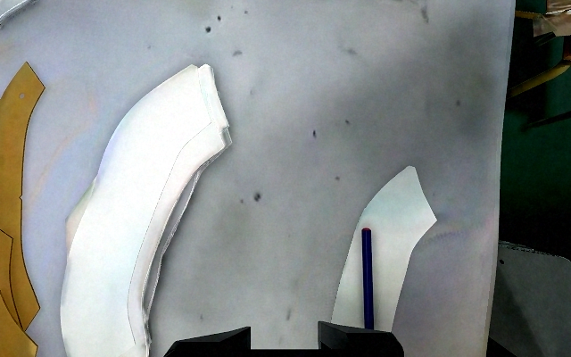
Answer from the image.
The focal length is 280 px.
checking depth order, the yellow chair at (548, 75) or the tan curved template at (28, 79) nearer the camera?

the tan curved template

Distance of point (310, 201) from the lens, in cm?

around 23.5 centimetres

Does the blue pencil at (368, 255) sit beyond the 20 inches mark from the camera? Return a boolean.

false

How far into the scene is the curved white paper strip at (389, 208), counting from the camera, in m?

around 0.232 metres

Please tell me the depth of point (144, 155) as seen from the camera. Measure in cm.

around 22.2 centimetres

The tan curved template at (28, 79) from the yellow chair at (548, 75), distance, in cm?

around 95.8 centimetres

